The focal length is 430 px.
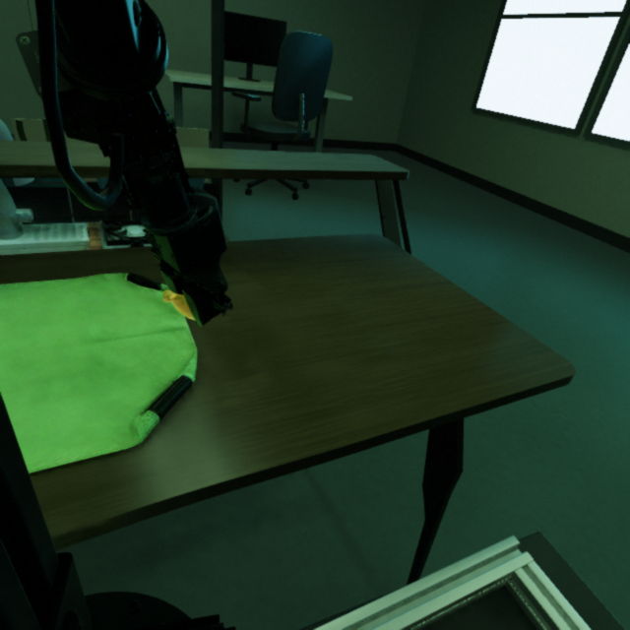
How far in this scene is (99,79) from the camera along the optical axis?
0.179m

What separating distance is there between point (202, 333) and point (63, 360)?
5.15 inches

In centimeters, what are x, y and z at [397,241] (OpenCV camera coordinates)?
(15.5, -13.8, 81.1)

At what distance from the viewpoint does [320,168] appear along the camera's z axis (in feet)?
2.113

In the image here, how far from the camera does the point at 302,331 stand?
1.608 ft

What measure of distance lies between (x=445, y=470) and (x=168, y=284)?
0.536 meters

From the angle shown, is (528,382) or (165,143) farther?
(528,382)

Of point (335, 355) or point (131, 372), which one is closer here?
point (131, 372)

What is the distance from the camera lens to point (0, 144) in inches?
21.13

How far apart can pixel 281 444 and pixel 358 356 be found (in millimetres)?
150

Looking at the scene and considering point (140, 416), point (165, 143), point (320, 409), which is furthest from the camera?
point (320, 409)

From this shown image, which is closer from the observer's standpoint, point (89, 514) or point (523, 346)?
point (89, 514)

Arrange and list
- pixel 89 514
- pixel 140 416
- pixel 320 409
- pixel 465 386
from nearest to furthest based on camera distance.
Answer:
pixel 89 514 < pixel 140 416 < pixel 320 409 < pixel 465 386

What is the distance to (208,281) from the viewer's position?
32.9 centimetres

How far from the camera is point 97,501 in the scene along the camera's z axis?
0.284 m

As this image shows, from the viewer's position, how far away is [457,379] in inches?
17.66

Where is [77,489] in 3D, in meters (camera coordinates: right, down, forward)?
(-0.160, 0.118, 0.290)

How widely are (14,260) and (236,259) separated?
28.1 centimetres

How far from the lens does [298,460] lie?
33.4 centimetres

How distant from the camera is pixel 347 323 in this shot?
1.697 feet

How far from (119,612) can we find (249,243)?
574 millimetres

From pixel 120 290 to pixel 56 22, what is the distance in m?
0.371

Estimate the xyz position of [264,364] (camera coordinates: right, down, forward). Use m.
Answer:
(-0.051, 0.050, 0.429)
